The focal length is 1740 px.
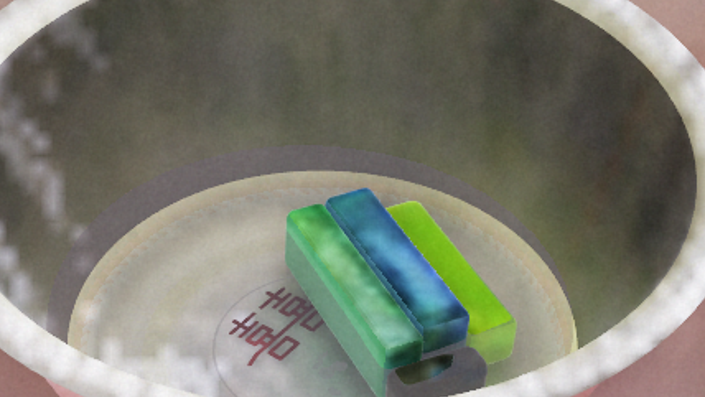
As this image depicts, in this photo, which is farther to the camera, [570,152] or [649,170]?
[570,152]

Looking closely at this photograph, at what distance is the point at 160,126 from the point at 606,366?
0.677ft

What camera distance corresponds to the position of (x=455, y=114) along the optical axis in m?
0.569

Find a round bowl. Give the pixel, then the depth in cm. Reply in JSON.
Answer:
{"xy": [546, 134], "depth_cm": 55.0}

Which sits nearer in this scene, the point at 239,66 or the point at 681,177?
the point at 681,177

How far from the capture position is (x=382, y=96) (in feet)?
1.888

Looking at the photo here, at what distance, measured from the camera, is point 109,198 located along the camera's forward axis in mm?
552

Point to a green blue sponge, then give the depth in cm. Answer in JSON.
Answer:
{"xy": [389, 251], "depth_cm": 52.6}

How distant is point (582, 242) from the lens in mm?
536

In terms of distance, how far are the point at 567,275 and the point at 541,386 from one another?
14.1 cm

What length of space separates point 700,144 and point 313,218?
0.414 feet

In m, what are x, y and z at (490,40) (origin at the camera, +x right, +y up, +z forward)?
(0.044, 0.050, 0.556)

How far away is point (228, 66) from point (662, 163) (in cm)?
15.0

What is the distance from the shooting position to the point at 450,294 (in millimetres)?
513

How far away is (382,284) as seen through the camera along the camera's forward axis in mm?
519

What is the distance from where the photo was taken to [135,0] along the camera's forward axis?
54.5 centimetres

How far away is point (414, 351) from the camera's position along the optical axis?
0.501m

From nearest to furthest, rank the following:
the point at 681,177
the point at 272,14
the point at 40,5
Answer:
the point at 681,177 < the point at 40,5 < the point at 272,14

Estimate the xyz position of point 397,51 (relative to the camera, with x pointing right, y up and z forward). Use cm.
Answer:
(1.5, 4.8, 57.0)
